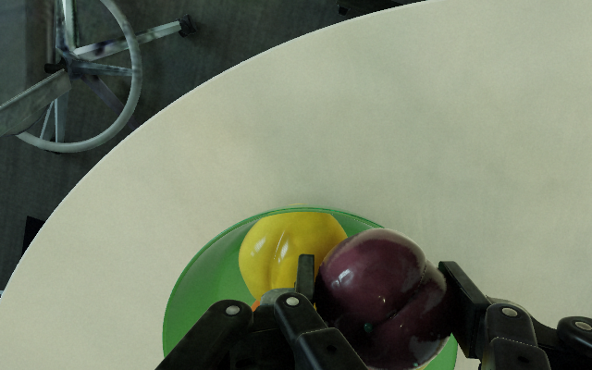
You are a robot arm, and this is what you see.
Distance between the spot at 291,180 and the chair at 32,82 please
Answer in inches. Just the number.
27.0

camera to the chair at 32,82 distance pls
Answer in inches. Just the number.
27.2

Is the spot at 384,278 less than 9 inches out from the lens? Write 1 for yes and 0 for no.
1

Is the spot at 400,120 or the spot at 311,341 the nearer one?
spot at 311,341

